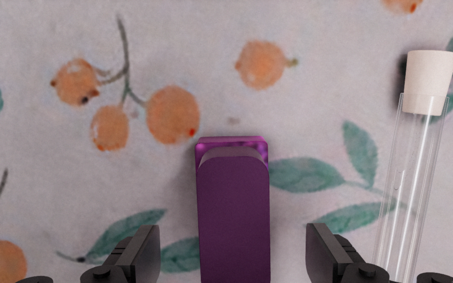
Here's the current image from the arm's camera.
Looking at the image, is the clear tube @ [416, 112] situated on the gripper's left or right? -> Right
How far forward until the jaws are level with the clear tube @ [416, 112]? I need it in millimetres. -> 15 millimetres
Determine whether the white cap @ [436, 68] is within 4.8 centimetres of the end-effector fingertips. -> No
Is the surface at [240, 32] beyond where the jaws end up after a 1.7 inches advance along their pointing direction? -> No
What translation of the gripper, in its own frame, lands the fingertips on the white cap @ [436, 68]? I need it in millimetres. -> Right: 86 millimetres, up: 74 millimetres, forward: 13 millimetres
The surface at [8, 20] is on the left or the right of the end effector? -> Left
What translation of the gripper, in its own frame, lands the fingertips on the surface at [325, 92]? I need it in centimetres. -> Right: 4.5 centimetres, up: 6.4 centimetres, forward: 3.1 centimetres
